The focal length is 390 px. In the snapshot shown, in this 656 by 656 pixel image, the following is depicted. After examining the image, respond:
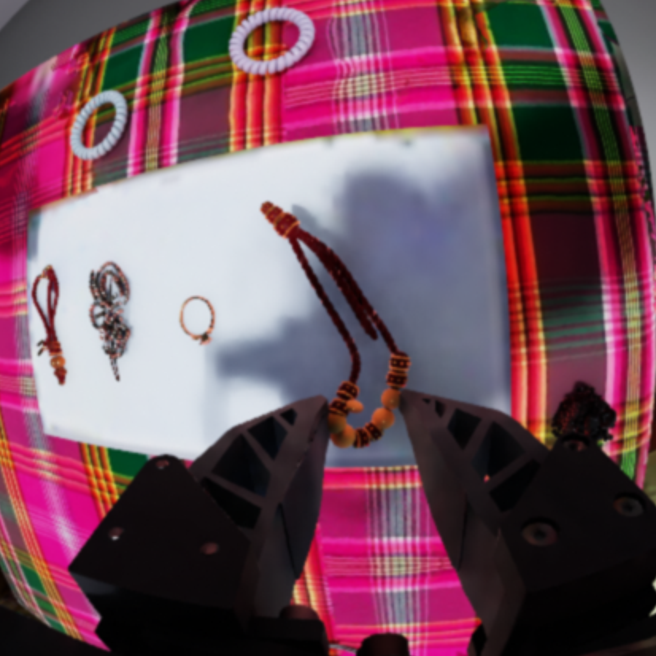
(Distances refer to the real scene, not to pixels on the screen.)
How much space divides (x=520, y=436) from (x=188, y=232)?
0.17 metres

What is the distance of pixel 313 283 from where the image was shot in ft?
0.40

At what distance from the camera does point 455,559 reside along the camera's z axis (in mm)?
64

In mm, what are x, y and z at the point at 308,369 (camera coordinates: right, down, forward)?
(-8, 18, 171)

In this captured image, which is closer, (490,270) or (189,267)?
(490,270)

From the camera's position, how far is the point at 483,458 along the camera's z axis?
81 millimetres

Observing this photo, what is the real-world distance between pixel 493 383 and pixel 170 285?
0.16 metres

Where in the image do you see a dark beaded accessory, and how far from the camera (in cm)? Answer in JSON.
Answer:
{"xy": [599, 416], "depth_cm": 15.0}

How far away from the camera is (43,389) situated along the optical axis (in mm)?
208

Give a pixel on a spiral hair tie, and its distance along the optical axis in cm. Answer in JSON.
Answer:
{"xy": [243, 65], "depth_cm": 19.1}

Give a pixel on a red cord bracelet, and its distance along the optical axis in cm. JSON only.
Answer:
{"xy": [385, 415], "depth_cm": 12.0}

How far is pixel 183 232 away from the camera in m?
0.18

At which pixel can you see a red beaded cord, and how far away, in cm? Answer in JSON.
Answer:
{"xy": [48, 343], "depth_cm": 19.8}

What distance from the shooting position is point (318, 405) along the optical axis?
114mm

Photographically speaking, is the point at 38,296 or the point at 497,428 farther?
the point at 38,296

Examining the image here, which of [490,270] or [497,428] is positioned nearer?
[497,428]

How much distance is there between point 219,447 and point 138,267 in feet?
0.45

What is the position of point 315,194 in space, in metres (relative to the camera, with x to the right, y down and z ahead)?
(-0.006, -0.059, 0.164)

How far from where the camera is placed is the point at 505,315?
0.15m

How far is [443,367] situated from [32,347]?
0.25m

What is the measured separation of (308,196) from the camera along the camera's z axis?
0.539ft
